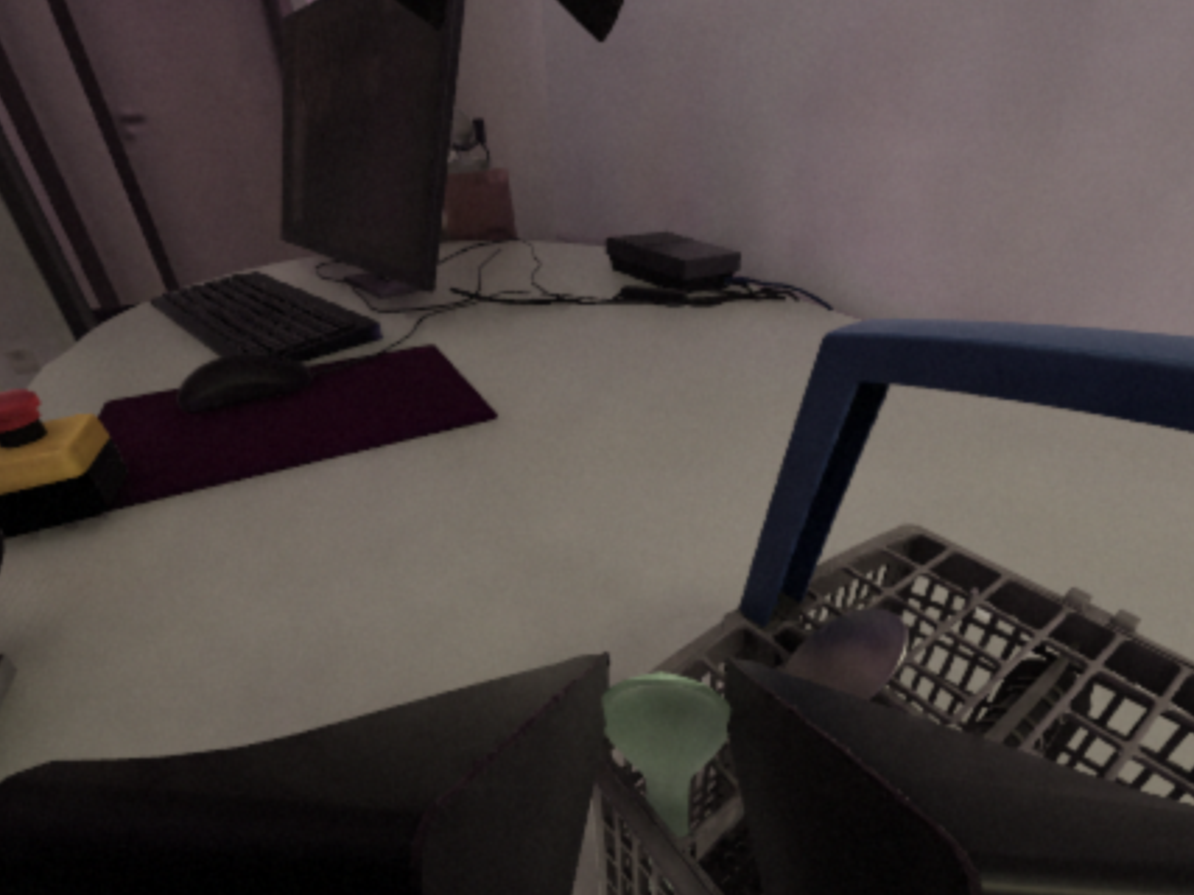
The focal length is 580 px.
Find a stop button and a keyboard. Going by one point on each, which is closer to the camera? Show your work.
Stop button: at (51, 460), depth: about 40.5 cm
Keyboard: at (227, 314), depth: about 82.4 cm
Comparison: 40.5 < 82.4
Closer: stop button
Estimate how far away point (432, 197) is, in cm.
70.3
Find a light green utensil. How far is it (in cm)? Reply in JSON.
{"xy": [644, 711], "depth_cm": 11.2}
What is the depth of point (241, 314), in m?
0.818
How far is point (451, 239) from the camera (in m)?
1.380
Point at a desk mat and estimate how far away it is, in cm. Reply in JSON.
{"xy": [339, 423], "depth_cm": 55.8}
